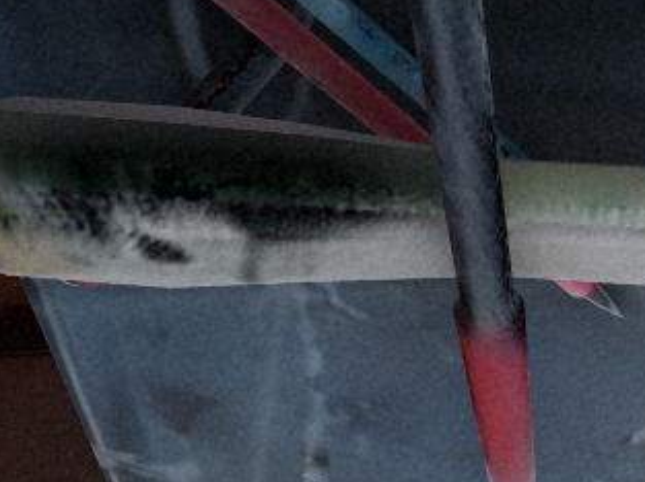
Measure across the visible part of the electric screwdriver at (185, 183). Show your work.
True size ≈ 3.4 cm
Endpoints: (178, 288), (190, 109)
Size in pixels = √((190 − 178)² + (288 − 109)²) = 179 px
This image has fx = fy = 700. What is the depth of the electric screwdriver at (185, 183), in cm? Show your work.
Distance = focal length × true size / size in pixels = 700 × 3.4 / 179 = 13.3 cm
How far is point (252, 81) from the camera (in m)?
0.143
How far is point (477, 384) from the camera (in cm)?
14.6
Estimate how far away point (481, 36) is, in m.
0.098
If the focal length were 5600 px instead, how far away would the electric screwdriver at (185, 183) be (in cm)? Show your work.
Distance = focal length × true size / size in pixels = 5600 × 3.4 / 179 = 106.4 cm
